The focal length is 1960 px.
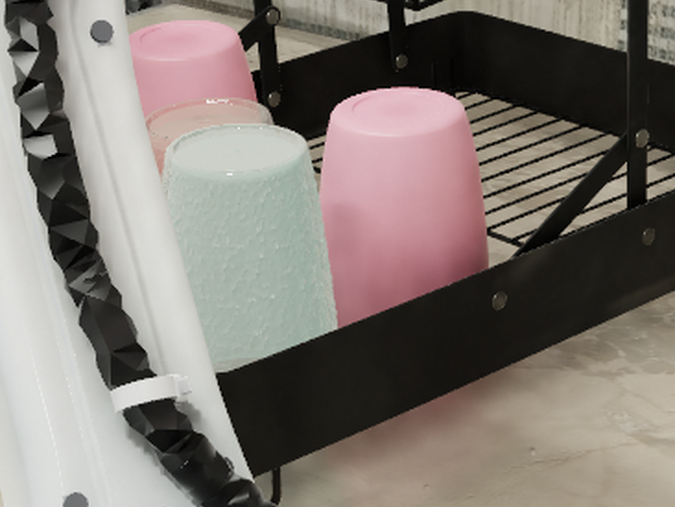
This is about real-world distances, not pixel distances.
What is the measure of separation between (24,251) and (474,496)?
0.413 meters

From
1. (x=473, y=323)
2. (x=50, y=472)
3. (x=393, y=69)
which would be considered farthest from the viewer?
(x=393, y=69)

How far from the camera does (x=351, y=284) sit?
858mm

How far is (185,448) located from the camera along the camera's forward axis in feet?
1.354

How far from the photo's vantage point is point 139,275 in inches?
16.87

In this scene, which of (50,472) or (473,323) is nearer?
(50,472)

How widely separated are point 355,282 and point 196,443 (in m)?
0.444

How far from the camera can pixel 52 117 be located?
0.418m

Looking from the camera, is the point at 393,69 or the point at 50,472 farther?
the point at 393,69

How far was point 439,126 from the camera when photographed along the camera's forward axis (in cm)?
83.6

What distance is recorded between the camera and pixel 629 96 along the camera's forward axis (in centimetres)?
87.3

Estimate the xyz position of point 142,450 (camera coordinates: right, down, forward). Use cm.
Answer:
(-4.2, 4.2, 41.8)

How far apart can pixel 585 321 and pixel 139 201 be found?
1.575 feet

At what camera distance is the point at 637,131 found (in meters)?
0.882

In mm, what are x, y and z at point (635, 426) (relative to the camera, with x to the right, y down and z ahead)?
(129, 75, 852)

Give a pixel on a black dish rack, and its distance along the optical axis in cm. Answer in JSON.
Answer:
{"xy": [351, 395], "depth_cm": 80.1}

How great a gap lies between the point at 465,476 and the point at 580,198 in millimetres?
139

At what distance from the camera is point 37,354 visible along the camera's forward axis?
41.9 cm
